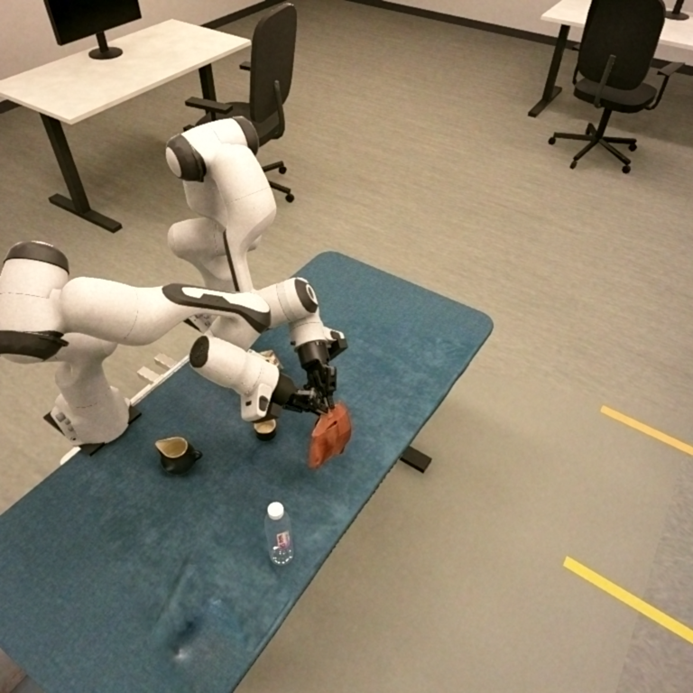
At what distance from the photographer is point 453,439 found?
244.6 centimetres

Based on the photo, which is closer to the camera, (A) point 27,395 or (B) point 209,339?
(B) point 209,339

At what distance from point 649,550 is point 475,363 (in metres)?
1.056

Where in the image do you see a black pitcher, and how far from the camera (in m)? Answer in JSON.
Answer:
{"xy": [180, 452], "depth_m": 1.506}

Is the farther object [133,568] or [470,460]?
[470,460]

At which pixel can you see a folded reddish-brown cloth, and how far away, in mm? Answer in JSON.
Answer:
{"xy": [328, 443], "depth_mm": 1343}

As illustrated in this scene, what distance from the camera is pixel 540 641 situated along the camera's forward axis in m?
1.896

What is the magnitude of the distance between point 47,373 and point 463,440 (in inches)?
75.99

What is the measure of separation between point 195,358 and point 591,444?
1.909 metres

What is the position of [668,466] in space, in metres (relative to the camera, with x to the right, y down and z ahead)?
(1.338, 0.497, 2.374)

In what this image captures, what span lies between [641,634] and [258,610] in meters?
1.416

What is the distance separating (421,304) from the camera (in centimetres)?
193.3

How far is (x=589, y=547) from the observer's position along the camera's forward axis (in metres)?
2.124

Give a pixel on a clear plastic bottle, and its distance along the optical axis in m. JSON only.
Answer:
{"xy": [282, 531], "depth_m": 1.191}

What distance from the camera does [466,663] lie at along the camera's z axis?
1.845 meters

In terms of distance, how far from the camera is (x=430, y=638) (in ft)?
6.219

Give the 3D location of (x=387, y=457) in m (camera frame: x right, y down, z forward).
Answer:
(0.109, 0.295, 1.510)

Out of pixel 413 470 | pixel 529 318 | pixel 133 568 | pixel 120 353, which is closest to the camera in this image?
pixel 133 568

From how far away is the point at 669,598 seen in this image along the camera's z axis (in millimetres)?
1999

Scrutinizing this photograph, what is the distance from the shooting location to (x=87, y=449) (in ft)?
4.915
